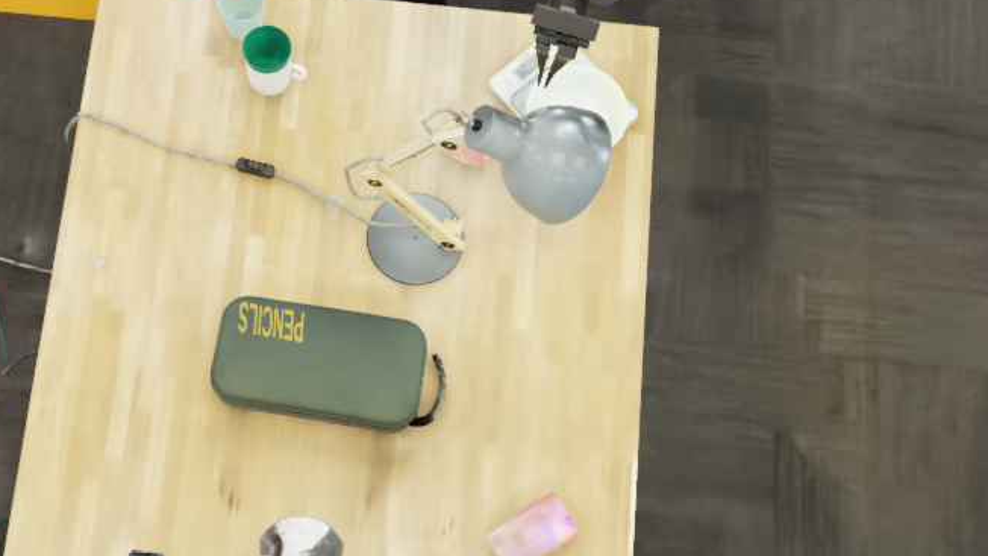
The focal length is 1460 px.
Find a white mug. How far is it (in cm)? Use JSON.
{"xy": [259, 55], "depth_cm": 231.3}
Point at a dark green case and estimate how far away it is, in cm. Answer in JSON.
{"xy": [259, 365], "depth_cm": 211.1}
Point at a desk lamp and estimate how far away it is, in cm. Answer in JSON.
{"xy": [552, 170], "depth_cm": 177.6}
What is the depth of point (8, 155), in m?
3.053
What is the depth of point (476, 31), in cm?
235.6
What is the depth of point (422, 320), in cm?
221.6
